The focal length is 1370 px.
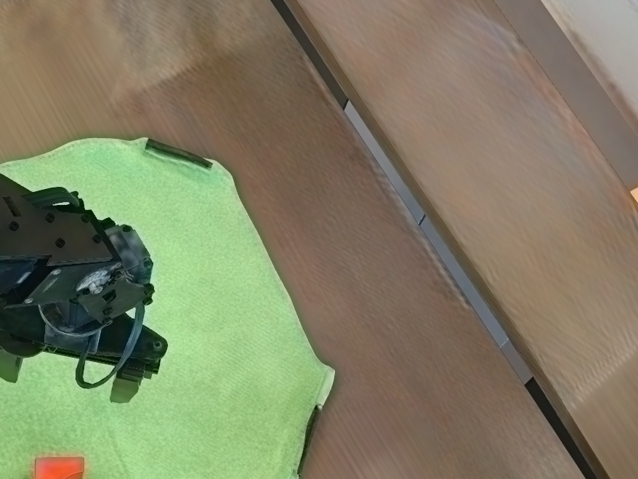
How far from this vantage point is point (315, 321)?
3.018ft

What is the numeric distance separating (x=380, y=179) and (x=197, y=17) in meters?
0.182

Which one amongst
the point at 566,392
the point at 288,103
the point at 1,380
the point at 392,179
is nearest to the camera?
the point at 566,392

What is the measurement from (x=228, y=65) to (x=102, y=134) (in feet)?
0.360

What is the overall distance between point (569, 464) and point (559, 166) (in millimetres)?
202

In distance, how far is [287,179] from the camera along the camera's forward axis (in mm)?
962

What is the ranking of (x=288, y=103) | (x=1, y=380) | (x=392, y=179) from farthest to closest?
1. (x=392, y=179)
2. (x=288, y=103)
3. (x=1, y=380)

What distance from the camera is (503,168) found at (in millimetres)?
852

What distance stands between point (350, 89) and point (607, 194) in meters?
0.174

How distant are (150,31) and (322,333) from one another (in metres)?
0.259

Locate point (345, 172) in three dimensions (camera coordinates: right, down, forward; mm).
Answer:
(19, -48, 975)

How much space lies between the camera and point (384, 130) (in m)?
0.846

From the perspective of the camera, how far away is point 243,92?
3.235 ft

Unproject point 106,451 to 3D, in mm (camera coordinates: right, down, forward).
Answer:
(-131, 131, 851)

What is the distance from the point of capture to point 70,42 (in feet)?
3.198

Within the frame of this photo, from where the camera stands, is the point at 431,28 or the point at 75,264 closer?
the point at 75,264

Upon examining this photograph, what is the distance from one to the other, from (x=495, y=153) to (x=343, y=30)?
0.412 feet

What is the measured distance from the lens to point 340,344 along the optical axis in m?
0.917

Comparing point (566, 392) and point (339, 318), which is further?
point (339, 318)

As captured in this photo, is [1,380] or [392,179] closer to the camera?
[1,380]

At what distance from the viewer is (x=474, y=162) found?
84.9cm

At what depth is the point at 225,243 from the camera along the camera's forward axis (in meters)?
0.929

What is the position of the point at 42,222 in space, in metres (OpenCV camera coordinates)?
(-0.123, -0.008, 0.611)
